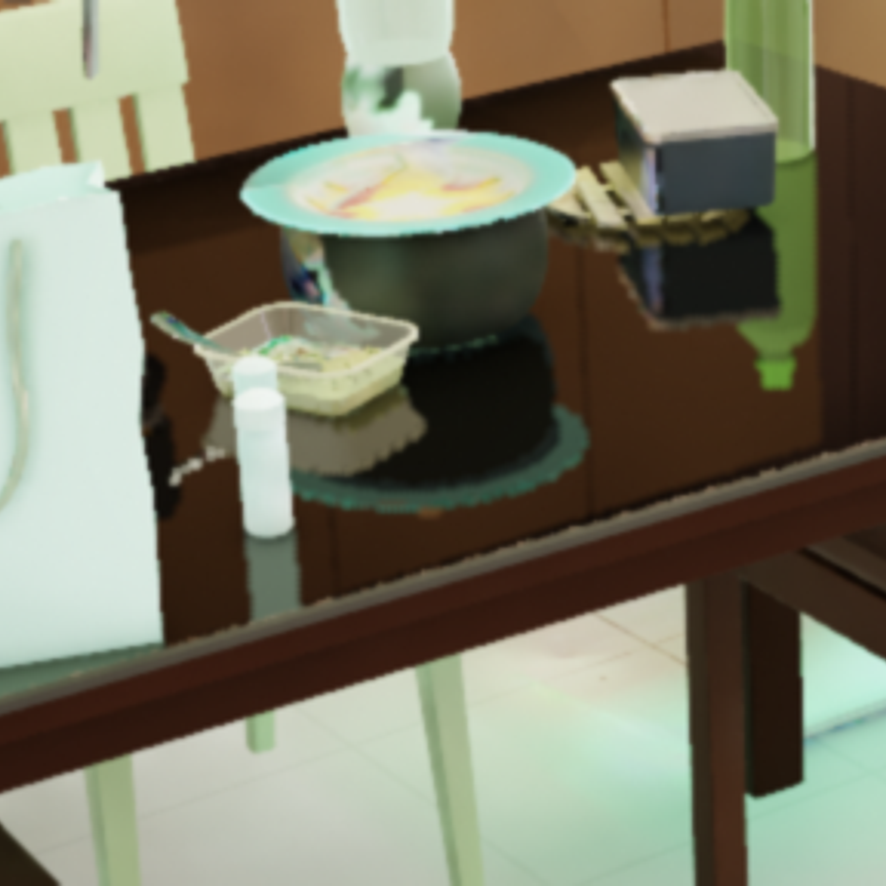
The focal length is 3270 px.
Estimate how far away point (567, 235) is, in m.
2.706
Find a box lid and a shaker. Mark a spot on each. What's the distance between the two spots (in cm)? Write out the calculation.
Box lid: pixel (681, 96), depth ~ 276.9 cm
Shaker: pixel (256, 447), depth ~ 213.0 cm
Gap in the image plane ~ 42.4 cm
Depth gap = 276.9 - 213.0 = 63.9 cm
Total distance = sqrt(gap in the image plane**2 + depth gap**2) = sqrt(42.4**2 + 63.9**2) = 76.7 cm
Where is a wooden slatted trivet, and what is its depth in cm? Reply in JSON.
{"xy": [619, 179], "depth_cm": 279.7}
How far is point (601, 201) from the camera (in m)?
2.745
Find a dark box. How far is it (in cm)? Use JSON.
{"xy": [672, 170], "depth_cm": 268.3}
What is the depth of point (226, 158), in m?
2.953
